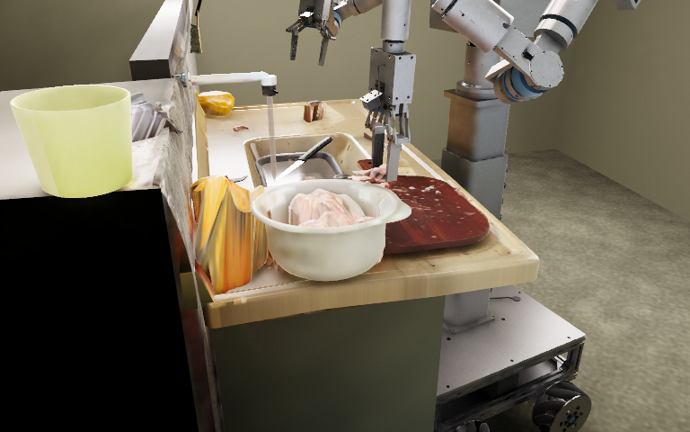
Question: distance the orange plastic bag near (241, 238) and the white tap near (271, 79)
A: 1.02 m B: 0.56 m C: 1.87 m
Answer: B: 0.56 m

Question: Tell me if the yellow chunky block near (213, 104) is farther away than the surface at (382, 135).
A: Yes B: No
Answer: A: Yes

Question: Could you estimate how far the black handled steel knife near (310, 154) is from the camera?
A: 1.63 m B: 2.43 m C: 5.43 m D: 3.63 m
Answer: A: 1.63 m

Question: Hey, which is nearer the camera, the white colander near (322, 262) or the yellow-green tub near (66, 129)?
A: the white colander B: the yellow-green tub
Answer: B: the yellow-green tub

Question: Which one is closer to the lens, the orange plastic bag near (241, 238) or the white tap near (271, 79), in this image?
A: the white tap B: the orange plastic bag
Answer: B: the orange plastic bag

Question: Which one is more in the foreground, the surface at (462, 364) or the surface at (438, 297)?
A: the surface at (438, 297) B: the surface at (462, 364)
Answer: A: the surface at (438, 297)

Question: What depth would a depth sensor at the camera report for the surface at (490, 275)?
A: 0.98 m B: 1.95 m
Answer: A: 0.98 m

